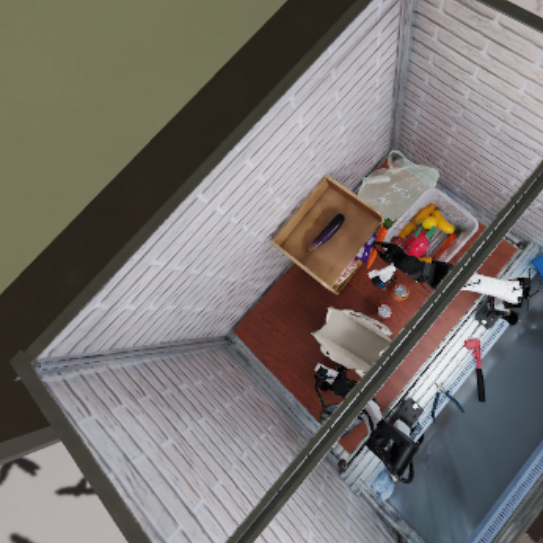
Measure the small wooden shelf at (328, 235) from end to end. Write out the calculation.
True span ≈ 32.4 cm
Edges: (303, 269), (358, 196)
Span in pixels = √((358 − 303)² + (269 − 196)²) = 91 px
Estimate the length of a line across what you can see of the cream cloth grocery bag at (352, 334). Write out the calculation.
True span ≈ 20.2 cm
Edges: (336, 362), (364, 315)
Span in pixels = √((364 − 336)² + (362 − 315)²) = 55 px
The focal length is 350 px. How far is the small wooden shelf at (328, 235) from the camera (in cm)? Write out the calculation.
Distance from the camera = focal length × true span ÷ span in pixels = 350 × 32.4 ÷ 91 = 124.6 cm
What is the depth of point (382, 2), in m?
0.824
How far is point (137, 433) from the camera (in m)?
0.762
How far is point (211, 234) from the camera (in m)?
0.908
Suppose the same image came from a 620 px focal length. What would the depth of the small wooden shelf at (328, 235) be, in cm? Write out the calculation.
Distance from the camera = focal length × true span ÷ span in pixels = 620 × 32.4 ÷ 91 = 220.7 cm
